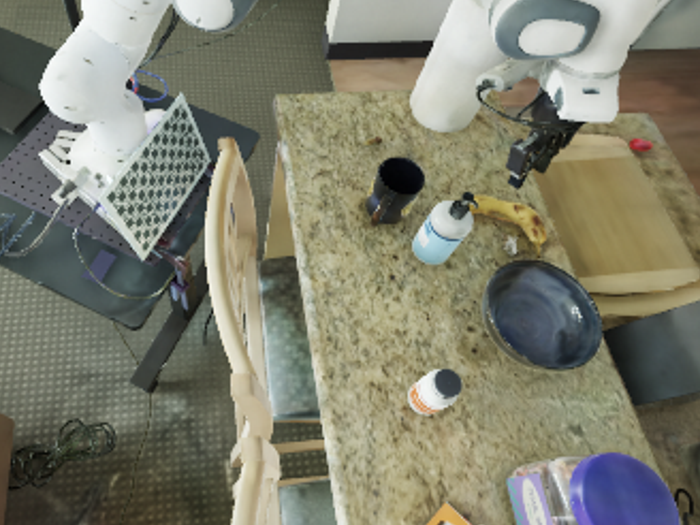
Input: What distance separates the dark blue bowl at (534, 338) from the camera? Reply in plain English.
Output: Estimated at 36.4 inches.
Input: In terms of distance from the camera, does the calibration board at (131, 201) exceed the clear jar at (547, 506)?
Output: Yes
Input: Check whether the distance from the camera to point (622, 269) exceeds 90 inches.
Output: No
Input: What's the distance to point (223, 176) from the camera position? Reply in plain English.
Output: The camera is 34.1 inches from point (223, 176).
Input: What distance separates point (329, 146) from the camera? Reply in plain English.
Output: Approximately 40.8 inches.
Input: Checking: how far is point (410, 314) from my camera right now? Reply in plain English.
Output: 35.7 inches or so.
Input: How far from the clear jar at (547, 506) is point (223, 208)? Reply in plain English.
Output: That's roughly 24.4 inches.
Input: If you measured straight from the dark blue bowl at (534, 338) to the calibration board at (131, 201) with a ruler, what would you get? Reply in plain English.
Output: About 30.4 inches.
